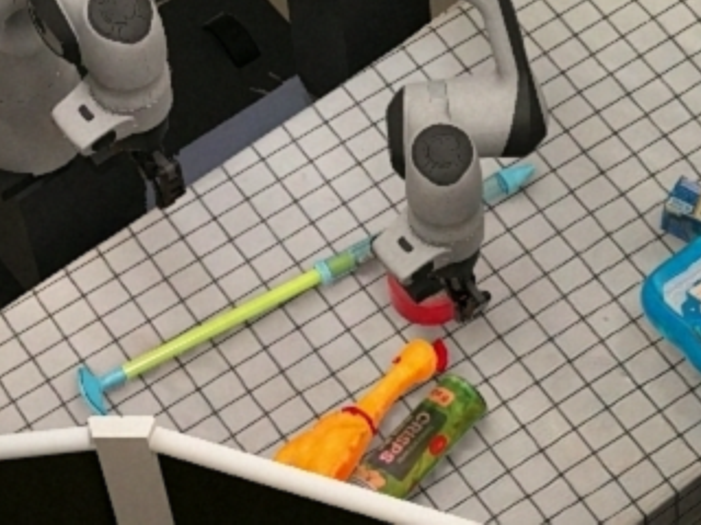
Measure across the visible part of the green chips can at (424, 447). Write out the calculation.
Actual size ≈ 6.2 cm
Edges: (399, 424), (439, 461)
Size in the image = sqrt((439 - 399)^2 + (461 - 424)^2) = 54 px
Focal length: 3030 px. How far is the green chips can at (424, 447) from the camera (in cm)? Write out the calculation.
Depth = focal length * actual size / size in the image = 3030 * 6.2 / 54 = 347.9 cm
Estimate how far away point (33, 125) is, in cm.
371.9
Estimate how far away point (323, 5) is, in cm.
400.3
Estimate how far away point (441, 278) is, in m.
3.537
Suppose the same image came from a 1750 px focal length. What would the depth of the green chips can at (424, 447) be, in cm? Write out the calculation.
Depth = focal length * actual size / size in the image = 1750 * 6.2 / 54 = 200.9 cm
